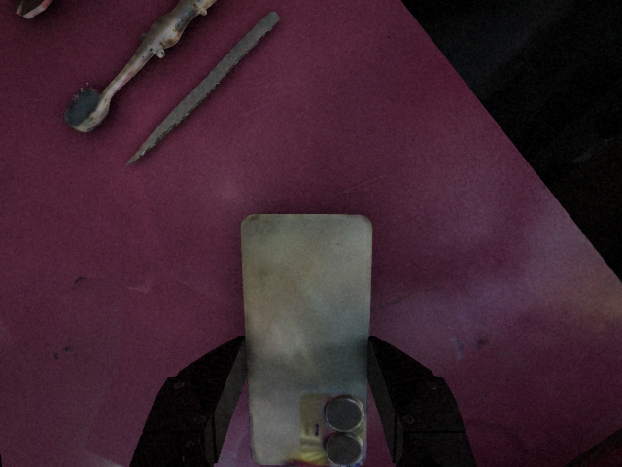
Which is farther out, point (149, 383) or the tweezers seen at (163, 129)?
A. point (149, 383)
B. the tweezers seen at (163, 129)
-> A
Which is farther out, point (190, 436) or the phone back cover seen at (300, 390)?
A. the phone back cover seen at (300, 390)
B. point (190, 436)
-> A
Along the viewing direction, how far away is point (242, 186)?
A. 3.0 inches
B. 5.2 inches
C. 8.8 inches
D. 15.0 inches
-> C
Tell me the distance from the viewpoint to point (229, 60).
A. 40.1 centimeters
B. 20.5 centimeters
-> B
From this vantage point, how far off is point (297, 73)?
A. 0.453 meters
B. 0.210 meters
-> B
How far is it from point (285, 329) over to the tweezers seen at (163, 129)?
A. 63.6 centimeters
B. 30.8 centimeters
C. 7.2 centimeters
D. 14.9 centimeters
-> D
